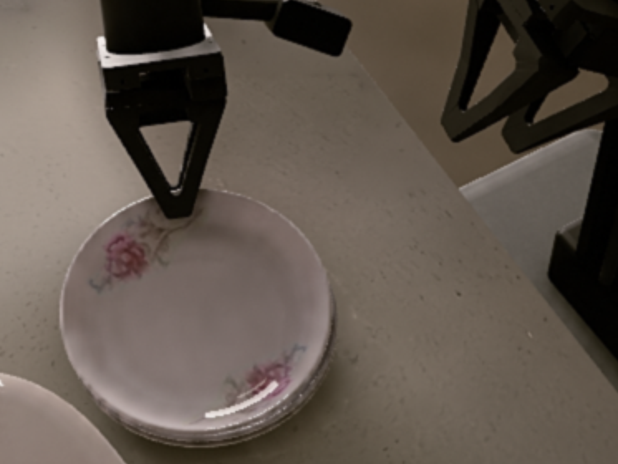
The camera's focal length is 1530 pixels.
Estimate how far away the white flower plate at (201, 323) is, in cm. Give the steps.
Actual size ~ 15.2 cm
Opposite edges: (61, 331), (331, 294)
Size in the image = sqrt((331 - 61)**2 + (331 - 294)**2) = 273 px
Depth = focal length * actual size / size in the image = 1530 * 15.2 / 273 = 85.2 cm
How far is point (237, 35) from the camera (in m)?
1.039
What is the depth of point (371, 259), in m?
0.916
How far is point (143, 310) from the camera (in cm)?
87.7
